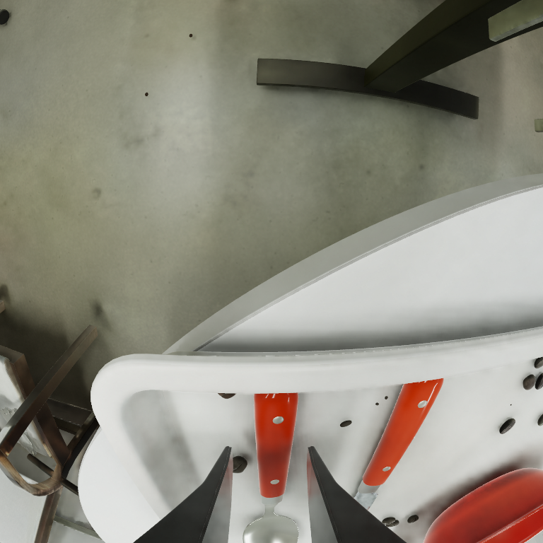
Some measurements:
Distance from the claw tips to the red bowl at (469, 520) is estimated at 16.3 centimeters.
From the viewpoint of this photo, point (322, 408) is 12.5 centimeters away.
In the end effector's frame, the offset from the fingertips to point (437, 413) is 8.5 centimeters to the right, 1.0 centimeters up and 0.9 centimeters forward.
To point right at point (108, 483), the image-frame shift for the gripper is down.
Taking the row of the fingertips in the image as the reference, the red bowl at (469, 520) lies below it.
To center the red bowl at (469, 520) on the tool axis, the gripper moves 13.7 centimeters to the right and 8.8 centimeters down.
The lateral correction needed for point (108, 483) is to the left.
